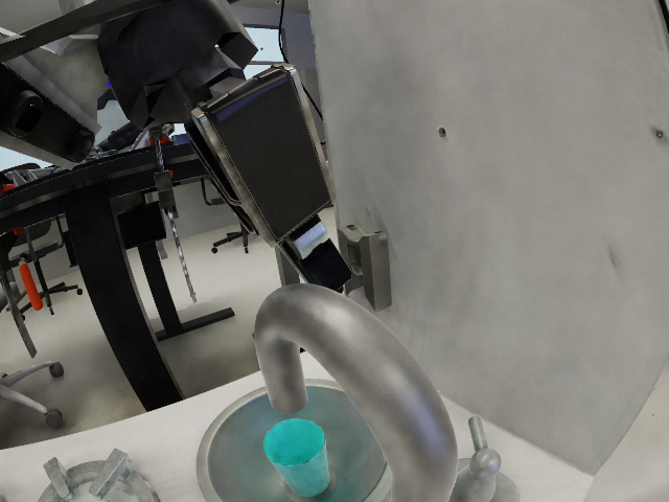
The camera is separated from the tap spout at (363, 364) by 6.3 cm.
The camera is separated from the turquoise cup at (289, 442) by 22.0 cm.
The camera is separated from point (389, 188) by 22.5 cm.
The camera is separated from the office chair at (56, 417) by 58.4 cm.
The camera is separated from point (467, 272) by 18.3 cm.
